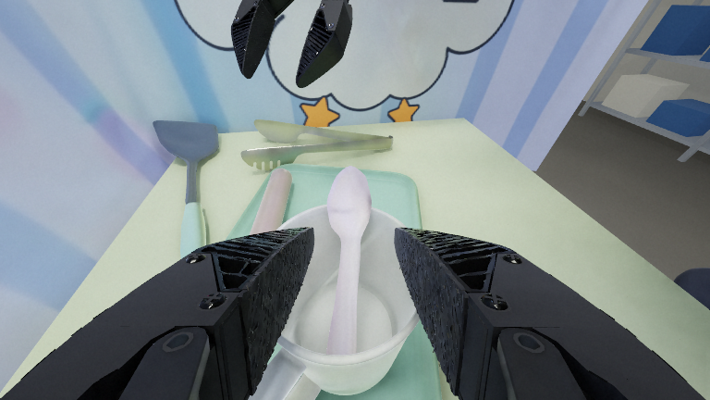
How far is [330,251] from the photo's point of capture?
19.8cm

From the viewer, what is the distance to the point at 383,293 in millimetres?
213

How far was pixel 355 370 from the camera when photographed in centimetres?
11.3

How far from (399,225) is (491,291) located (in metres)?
0.105

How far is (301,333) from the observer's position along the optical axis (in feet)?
0.647

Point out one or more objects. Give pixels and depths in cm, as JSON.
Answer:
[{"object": "pink spoon", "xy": [346, 188], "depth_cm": 16.2}, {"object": "pink rolling pin", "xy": [277, 201], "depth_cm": 28.4}]

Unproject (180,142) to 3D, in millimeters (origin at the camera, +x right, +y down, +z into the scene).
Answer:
(-298, -99, 400)

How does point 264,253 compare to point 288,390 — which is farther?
point 288,390

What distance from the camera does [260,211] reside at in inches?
10.58

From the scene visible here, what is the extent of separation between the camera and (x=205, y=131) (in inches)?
17.13

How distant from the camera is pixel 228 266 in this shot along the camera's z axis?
0.067m

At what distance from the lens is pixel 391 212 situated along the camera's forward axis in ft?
1.021

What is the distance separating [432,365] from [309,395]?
0.302 feet

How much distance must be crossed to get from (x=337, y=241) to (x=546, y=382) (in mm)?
167

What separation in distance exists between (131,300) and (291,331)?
0.505ft

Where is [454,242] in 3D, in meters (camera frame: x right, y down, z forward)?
(0.035, 0.015, 0.081)

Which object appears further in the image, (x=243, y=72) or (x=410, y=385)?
(x=243, y=72)

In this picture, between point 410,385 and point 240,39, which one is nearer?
point 410,385
